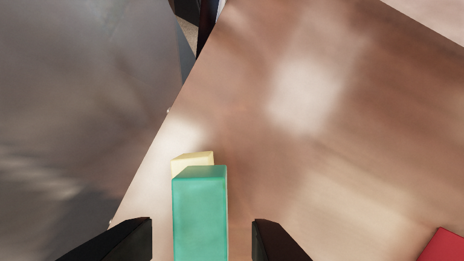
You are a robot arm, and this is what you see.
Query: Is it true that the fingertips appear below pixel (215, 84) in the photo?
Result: Yep.
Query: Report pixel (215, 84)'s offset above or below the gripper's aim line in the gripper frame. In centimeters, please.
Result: Up: 9.5 centimeters.
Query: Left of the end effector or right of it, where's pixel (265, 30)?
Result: Right.
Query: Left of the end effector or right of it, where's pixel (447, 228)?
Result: Right.
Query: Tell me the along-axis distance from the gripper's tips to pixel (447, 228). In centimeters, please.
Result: 5.9 centimeters.
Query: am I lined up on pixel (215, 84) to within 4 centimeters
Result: Nope.
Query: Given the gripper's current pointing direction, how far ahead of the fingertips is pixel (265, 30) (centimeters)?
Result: 5.9 centimeters.
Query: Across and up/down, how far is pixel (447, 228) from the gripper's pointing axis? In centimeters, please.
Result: Right: 21.6 centimeters, down: 3.9 centimeters.
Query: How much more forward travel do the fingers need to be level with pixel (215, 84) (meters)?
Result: 0.059 meters.
